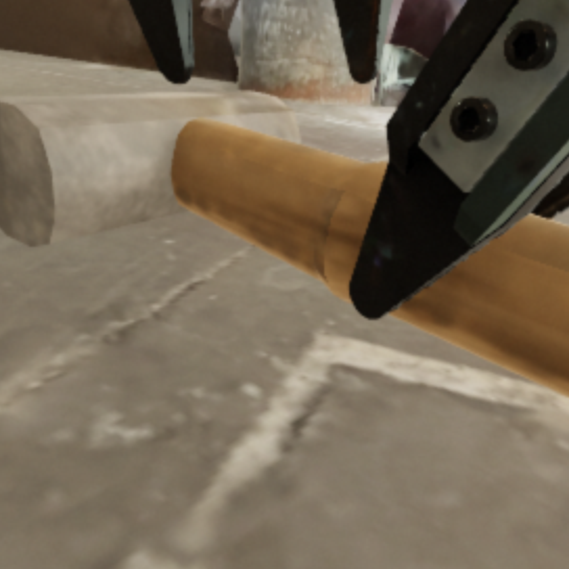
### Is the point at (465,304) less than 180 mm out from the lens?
yes

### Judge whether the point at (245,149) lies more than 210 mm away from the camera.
no

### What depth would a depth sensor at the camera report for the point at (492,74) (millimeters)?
64 mm

